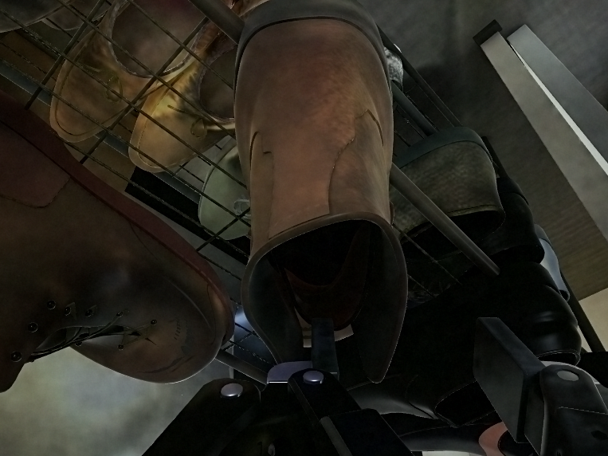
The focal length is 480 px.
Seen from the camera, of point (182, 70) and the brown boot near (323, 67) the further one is point (182, 70).
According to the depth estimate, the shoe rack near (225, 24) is 270 millimeters from the camera.
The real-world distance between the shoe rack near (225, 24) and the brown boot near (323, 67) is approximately 94 millimeters.
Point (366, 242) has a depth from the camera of 236 millimeters.
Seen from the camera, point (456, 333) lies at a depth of 424 millimeters.
